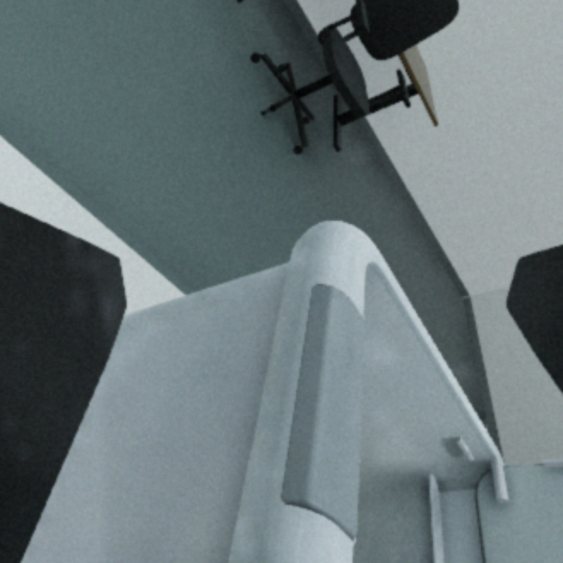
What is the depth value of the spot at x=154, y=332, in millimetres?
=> 254 mm.
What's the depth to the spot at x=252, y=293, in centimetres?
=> 23.3 cm.
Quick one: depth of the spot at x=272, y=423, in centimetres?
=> 16.0 cm.
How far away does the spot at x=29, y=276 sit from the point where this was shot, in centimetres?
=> 6.2 cm.
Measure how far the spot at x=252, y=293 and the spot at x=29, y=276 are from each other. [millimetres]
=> 172 mm.
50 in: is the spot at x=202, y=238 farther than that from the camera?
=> Yes.
